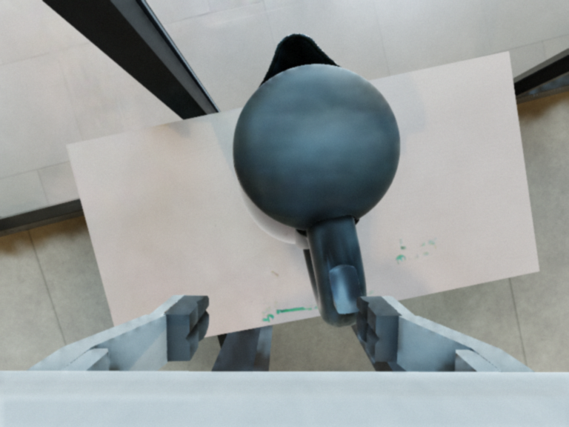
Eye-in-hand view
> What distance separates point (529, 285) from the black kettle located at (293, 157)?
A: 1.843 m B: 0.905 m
A: 1.843 m
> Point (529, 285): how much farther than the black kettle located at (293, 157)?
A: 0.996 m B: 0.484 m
A: 0.996 m
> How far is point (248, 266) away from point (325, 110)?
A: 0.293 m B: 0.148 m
A: 0.293 m
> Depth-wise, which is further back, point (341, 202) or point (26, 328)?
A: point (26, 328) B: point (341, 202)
A: point (26, 328)
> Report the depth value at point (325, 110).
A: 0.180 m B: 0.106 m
B: 0.106 m
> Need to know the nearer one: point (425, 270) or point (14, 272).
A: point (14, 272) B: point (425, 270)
B: point (425, 270)
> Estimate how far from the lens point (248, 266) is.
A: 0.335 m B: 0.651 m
A: 0.335 m
